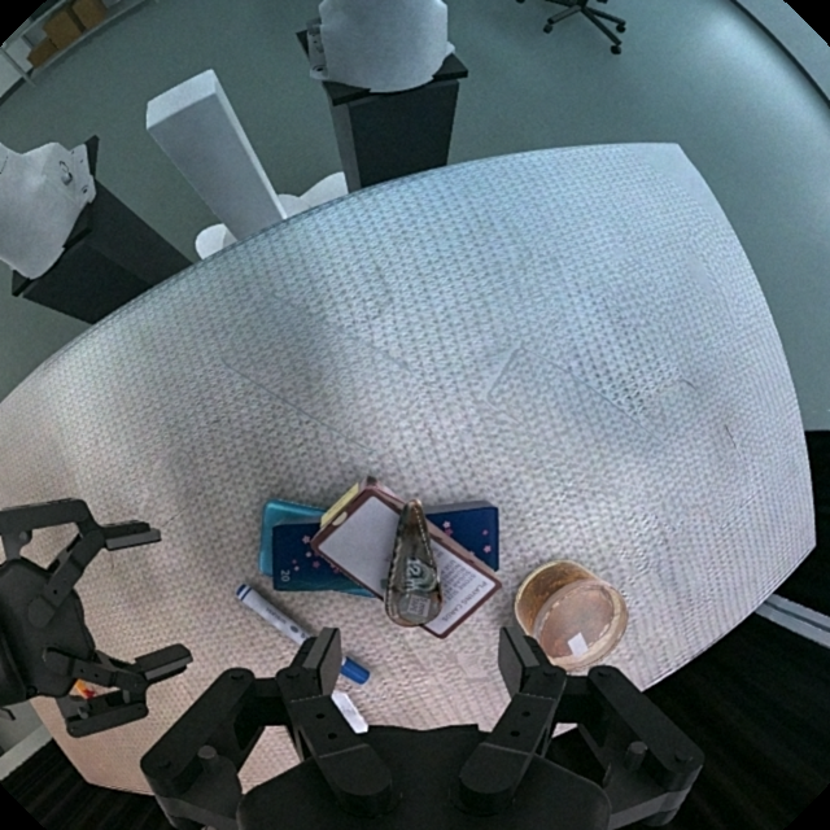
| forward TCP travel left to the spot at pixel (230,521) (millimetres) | 153 |
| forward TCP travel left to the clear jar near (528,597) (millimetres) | 134 |
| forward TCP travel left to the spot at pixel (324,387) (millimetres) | 153 |
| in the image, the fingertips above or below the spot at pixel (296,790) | above |
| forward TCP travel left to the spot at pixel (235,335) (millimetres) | 150 |
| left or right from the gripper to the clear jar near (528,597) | right |
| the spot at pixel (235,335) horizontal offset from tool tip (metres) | 0.162 to the left |
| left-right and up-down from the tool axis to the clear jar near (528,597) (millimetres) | 90 to the right, 36 down |
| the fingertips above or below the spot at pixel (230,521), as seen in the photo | below |
